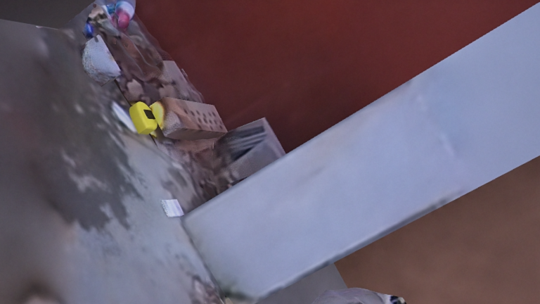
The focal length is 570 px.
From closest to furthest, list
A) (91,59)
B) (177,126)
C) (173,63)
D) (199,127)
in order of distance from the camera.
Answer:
(91,59)
(177,126)
(199,127)
(173,63)

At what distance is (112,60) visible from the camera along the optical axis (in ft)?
4.478

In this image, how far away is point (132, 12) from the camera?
153.6cm

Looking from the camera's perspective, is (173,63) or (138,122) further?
(173,63)

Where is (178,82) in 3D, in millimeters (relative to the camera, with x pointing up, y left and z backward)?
(193, 254, -1585)

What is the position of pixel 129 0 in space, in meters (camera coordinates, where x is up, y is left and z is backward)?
(0.412, 0.384, -1.546)

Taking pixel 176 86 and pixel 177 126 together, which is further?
pixel 176 86

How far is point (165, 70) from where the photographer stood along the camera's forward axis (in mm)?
1555

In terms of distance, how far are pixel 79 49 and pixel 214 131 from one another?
1.357ft

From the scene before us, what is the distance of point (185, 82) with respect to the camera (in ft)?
5.332

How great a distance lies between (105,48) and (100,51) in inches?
1.24

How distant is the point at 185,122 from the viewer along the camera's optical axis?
141.2 centimetres

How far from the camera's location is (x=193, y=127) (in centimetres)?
144.0

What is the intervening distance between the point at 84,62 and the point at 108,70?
0.057 meters

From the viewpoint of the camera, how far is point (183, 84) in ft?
5.270

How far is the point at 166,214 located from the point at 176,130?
0.727ft

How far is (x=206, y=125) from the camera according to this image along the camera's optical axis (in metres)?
1.522
